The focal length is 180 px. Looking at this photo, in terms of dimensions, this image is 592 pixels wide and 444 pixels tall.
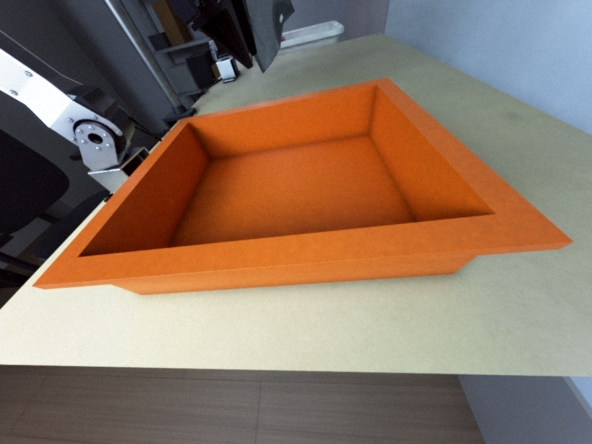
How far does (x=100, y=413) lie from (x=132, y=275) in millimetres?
1349

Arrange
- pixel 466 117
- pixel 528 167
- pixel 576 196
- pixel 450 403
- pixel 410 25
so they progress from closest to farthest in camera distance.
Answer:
pixel 576 196 → pixel 528 167 → pixel 466 117 → pixel 450 403 → pixel 410 25

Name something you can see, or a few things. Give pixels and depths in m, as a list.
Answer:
- tub (366,193): 0.232 m

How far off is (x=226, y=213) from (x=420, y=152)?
23.9 cm

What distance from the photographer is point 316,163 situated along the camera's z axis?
29.0cm

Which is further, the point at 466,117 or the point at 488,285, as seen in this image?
the point at 466,117

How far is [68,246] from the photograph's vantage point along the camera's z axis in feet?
0.510

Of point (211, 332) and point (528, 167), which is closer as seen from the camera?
point (211, 332)

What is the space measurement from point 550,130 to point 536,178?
11.9 centimetres

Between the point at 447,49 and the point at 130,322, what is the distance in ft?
3.551

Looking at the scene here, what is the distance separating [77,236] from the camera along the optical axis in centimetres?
16.2

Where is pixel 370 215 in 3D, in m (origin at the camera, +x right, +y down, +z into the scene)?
(0.088, -0.008, 0.210)

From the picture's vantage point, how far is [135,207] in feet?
0.645

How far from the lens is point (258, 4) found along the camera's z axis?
54.5 centimetres

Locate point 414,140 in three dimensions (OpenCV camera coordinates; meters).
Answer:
(0.121, -0.083, 0.183)

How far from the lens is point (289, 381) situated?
78.4cm

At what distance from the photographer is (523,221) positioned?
102mm

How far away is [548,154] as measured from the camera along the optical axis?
22.7 cm
